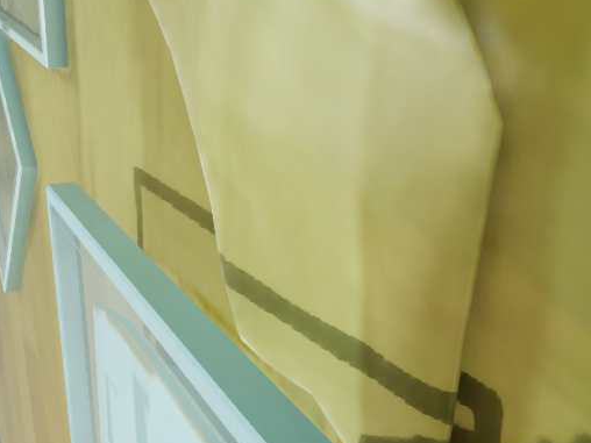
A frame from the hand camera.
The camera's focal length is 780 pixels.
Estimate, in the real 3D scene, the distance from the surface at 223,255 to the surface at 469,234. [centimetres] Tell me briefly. Straight line: 10.4 centimetres.
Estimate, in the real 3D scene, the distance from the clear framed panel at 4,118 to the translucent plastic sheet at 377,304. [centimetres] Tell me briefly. Straight line: 49.3 centimetres.
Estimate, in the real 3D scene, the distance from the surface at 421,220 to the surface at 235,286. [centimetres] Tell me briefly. Straight line: 8.9 centimetres.
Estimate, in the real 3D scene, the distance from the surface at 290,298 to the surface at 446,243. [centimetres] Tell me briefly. Straight line: 6.3 centimetres.
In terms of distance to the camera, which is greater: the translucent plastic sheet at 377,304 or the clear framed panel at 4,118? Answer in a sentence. The clear framed panel, it's more distant.
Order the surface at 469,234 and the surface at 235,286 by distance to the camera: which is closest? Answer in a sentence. The surface at 469,234 is closer to the camera.
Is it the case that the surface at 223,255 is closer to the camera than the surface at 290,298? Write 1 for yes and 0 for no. 0
